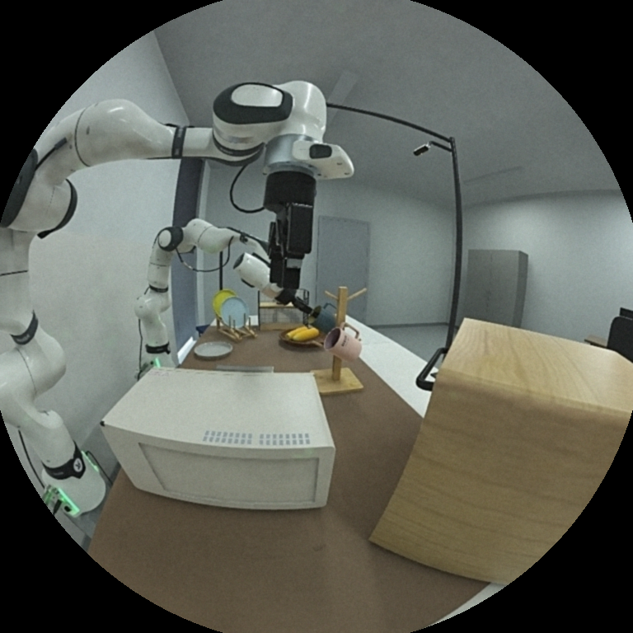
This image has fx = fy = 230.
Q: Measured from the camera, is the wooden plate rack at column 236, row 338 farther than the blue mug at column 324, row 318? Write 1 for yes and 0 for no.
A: 1
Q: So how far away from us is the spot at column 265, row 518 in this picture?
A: 27.8cm
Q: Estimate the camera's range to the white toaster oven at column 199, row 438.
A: 23.9cm
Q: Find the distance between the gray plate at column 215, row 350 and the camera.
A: 99.6cm
